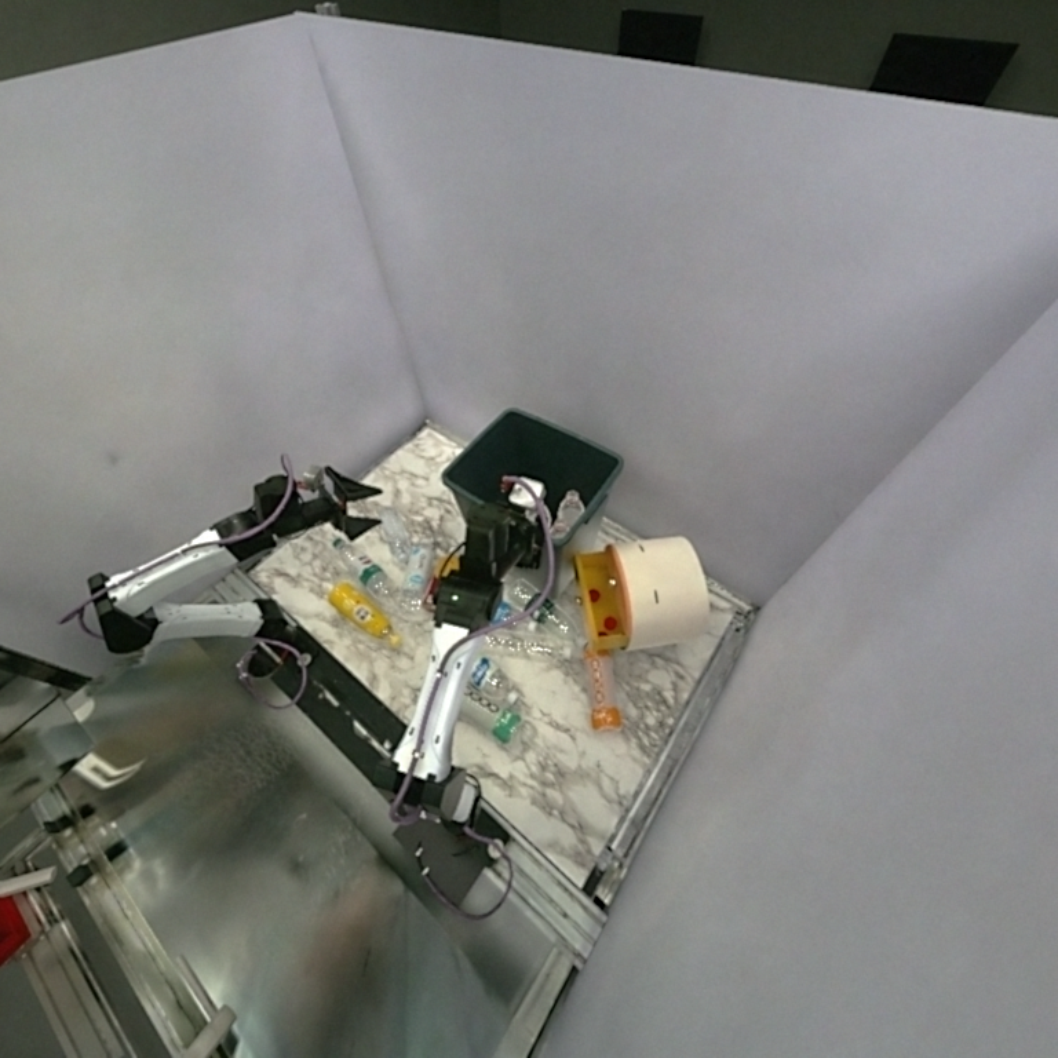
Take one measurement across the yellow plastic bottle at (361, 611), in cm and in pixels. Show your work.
Physical size ≈ 19.9 cm
Edges: (333, 588), (392, 637)
Size in pixels = √((392 − 333)² + (637 − 588)²) = 77 px
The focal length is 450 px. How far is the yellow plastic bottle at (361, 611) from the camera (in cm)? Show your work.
Distance = focal length × physical size ÷ size in pixels = 450 × 19.9 ÷ 77 = 116.3 cm
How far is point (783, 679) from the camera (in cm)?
65.1
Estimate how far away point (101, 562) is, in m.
0.978
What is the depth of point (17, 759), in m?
0.981
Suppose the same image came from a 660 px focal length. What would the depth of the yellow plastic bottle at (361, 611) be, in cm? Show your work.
Distance = focal length × physical size ÷ size in pixels = 660 × 19.9 ÷ 77 = 170.6 cm
